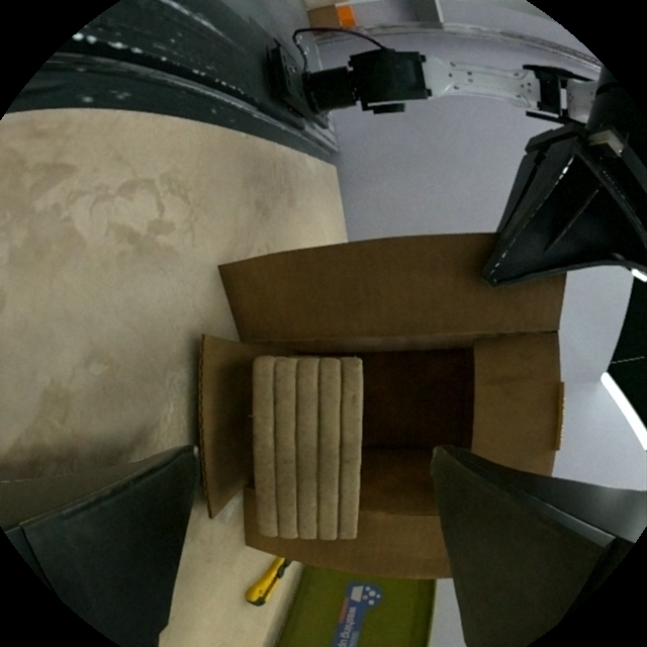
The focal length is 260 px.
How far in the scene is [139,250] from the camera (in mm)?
96

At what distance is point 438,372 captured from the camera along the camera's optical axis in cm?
25.2

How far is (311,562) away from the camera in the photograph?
0.422ft

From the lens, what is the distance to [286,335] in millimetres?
163

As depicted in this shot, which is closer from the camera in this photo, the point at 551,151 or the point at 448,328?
the point at 551,151

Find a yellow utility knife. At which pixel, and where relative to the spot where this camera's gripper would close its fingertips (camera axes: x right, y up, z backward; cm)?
(260, 590), offset (-5.1, -17.0, -5.6)

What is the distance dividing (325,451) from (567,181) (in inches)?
6.75

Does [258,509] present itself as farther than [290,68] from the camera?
No

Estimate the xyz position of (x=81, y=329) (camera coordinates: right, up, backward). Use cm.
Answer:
(-9.1, -0.2, -6.9)

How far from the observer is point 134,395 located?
92mm

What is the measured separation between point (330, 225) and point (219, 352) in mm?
362

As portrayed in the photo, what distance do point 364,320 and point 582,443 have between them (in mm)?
861

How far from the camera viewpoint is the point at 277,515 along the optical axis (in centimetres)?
10.1

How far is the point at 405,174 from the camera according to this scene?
525 millimetres

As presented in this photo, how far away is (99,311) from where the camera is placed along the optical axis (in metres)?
0.078

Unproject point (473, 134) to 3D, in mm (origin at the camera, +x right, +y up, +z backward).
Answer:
(350, 440, -431)

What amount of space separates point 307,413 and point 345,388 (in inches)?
0.76

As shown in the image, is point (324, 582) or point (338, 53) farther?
point (338, 53)
